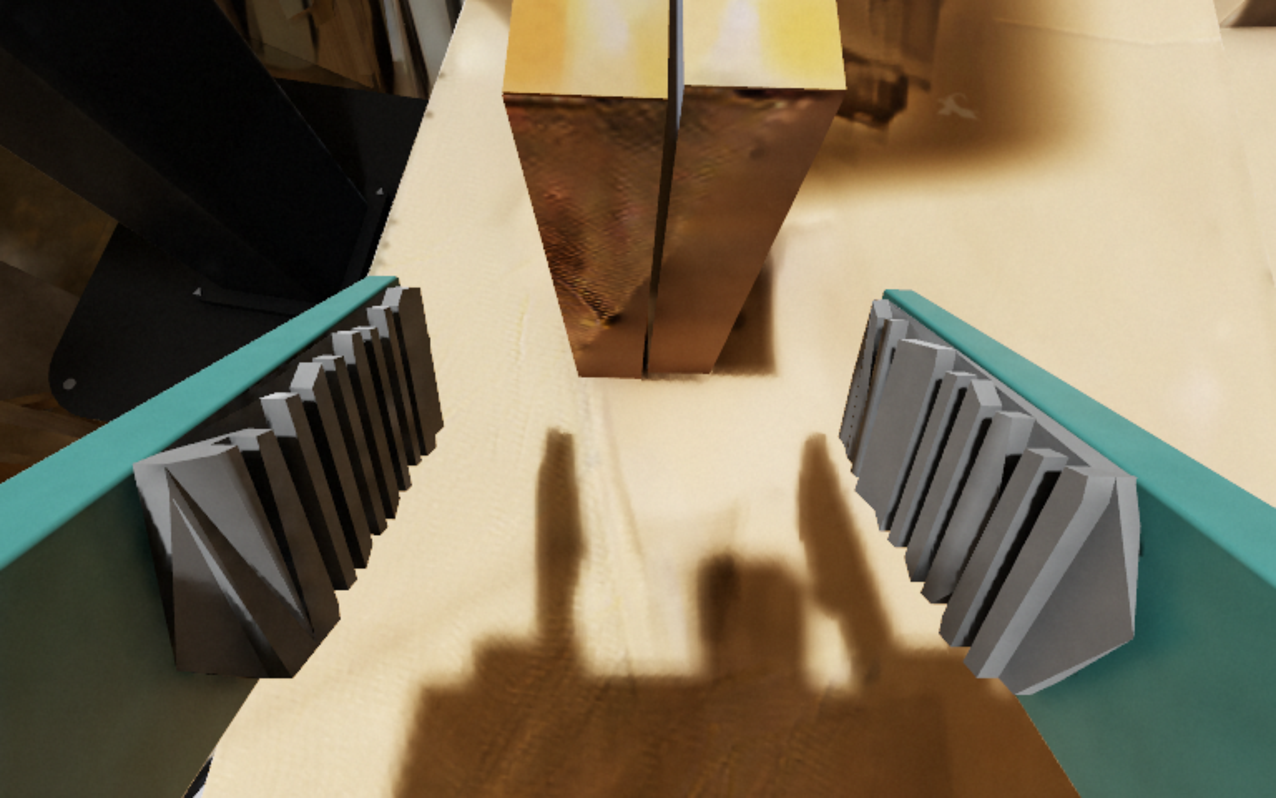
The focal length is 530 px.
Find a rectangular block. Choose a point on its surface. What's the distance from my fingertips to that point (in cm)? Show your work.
Where the fingertips would meet: at (640, 363), depth ≈ 7.9 cm
Rectangular block: at (587, 158), depth ≈ 7.0 cm
Ahead = object depth - fingertip depth = 7.0 - 7.9 = -0.9 cm
Right of the fingertips ≈ -0.7 cm
Down from the fingertips ≈ -2.6 cm
Straight-line distance = √(ahead² + right² + down²) = √((-0.9)² + (-0.7)² + (-2.6)²) = 2.8 cm
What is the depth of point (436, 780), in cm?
13.2
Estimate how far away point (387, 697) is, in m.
0.136
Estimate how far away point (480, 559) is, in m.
0.146
